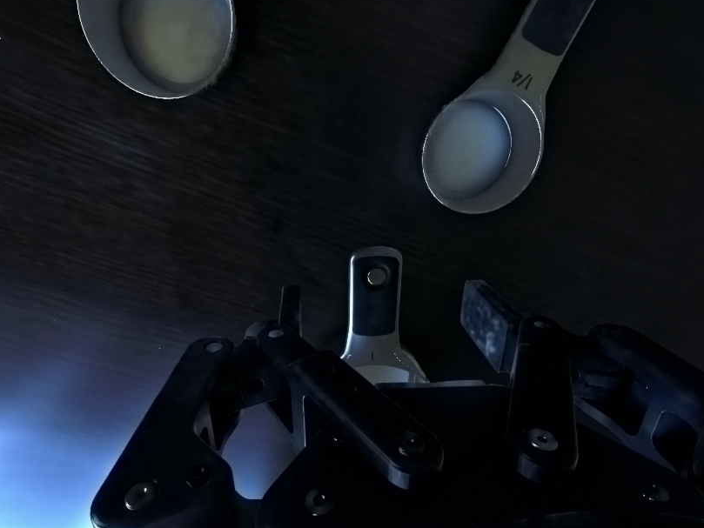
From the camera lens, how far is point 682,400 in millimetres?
98

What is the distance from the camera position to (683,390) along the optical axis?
9.8cm

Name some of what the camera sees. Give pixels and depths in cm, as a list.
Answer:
- small metal measuring cup [479, 150]: 21.6 cm

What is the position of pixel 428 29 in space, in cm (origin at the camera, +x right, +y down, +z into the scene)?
(3.5, -11.6, 19.4)

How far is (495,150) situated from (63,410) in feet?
1.068

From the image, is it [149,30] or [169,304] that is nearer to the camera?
[149,30]

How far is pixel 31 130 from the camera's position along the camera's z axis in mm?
184

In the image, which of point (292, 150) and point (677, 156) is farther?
point (677, 156)

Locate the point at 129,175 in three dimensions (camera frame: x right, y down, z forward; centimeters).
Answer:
(-12.5, -4.9, 19.8)

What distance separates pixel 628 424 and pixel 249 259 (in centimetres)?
18.4

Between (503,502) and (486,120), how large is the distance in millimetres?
190

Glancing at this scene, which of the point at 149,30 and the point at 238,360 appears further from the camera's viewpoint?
the point at 149,30

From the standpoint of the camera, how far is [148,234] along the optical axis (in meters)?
0.210

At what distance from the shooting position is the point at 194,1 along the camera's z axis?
175mm

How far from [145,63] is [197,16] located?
0.112 feet

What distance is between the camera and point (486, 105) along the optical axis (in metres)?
0.209

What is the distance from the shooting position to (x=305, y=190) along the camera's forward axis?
21.3 centimetres

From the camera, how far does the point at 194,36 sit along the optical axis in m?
0.180
